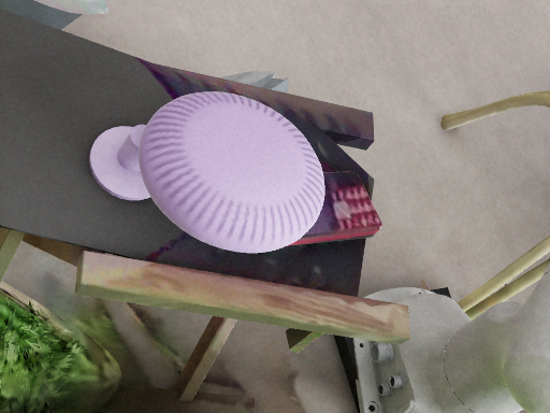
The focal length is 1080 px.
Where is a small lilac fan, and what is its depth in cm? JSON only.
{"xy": [263, 171], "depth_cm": 86.5}
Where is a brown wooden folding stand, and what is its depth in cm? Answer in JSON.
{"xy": [368, 324], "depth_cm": 96.1}
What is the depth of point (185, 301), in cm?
90.9
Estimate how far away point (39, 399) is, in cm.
111.7
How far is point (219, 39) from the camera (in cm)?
147.9
